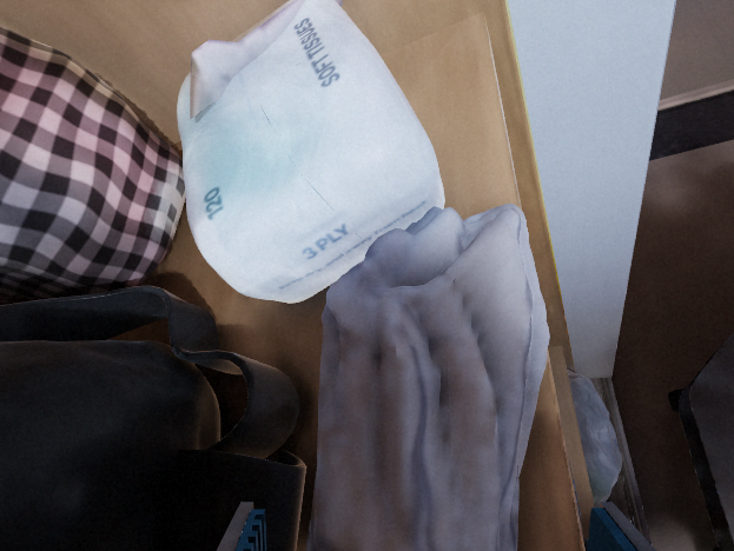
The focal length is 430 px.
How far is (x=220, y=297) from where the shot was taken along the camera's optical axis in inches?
10.02

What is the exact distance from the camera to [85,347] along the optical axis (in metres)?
0.18

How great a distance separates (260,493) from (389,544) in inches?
2.29

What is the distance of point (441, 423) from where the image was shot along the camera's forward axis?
115 millimetres

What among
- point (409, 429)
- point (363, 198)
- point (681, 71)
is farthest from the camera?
point (681, 71)

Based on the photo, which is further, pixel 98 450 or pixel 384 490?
pixel 98 450

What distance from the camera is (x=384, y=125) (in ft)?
0.52

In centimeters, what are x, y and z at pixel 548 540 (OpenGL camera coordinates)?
(6.0, -8.8, -14.0)

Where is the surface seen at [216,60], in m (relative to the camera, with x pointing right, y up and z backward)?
(-0.073, 0.104, -0.206)

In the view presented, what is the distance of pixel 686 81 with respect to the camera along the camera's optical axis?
1489 mm

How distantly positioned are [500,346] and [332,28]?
16.0cm

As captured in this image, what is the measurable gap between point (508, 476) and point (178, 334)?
162 millimetres

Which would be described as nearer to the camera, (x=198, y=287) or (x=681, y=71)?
(x=198, y=287)

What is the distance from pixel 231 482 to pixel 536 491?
106 mm

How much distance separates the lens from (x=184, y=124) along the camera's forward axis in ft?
0.71

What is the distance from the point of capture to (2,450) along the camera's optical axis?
116mm

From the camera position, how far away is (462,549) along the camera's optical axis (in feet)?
0.34
